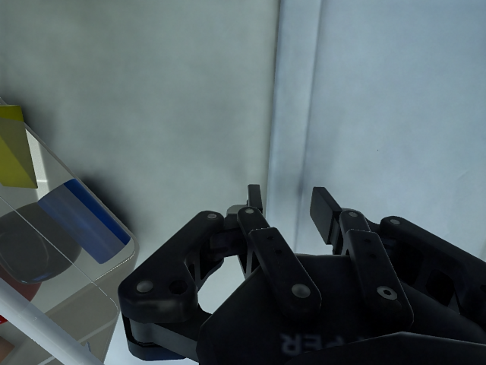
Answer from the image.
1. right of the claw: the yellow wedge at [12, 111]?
No
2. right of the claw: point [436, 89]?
Yes
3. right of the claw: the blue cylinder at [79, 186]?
No
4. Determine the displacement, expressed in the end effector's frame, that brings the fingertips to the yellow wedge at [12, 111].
Left 7.3 inches, then up 2.2 inches, then forward 0.8 inches
